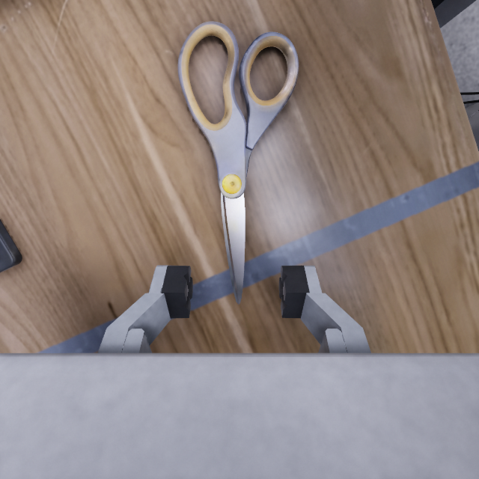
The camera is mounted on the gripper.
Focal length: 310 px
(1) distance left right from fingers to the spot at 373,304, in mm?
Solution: right 109 millimetres
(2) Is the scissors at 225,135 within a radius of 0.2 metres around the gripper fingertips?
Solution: yes
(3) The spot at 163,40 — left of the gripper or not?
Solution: yes
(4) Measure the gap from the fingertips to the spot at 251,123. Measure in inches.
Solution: approximately 4.7 inches
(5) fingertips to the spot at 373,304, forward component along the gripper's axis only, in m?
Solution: approximately 0.055 metres
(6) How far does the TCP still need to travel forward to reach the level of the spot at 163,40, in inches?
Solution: approximately 6.2 inches
